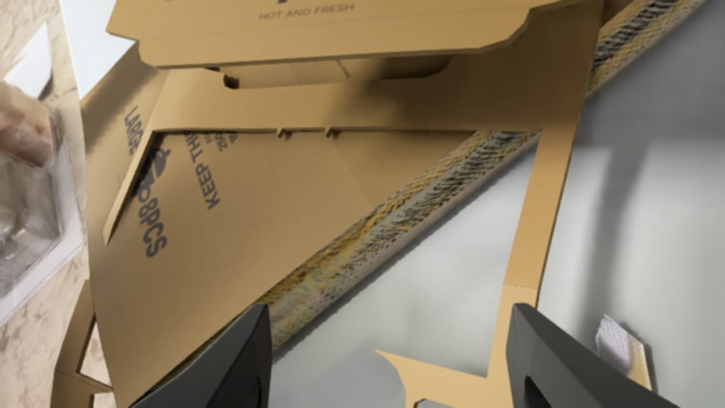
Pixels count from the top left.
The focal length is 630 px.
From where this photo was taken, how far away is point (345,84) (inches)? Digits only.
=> 12.9
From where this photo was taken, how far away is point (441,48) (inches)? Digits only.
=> 7.2
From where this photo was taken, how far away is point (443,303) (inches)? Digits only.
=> 11.4
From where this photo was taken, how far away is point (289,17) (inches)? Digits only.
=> 8.5
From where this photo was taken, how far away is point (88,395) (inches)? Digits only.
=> 14.0
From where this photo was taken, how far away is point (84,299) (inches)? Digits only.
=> 15.0
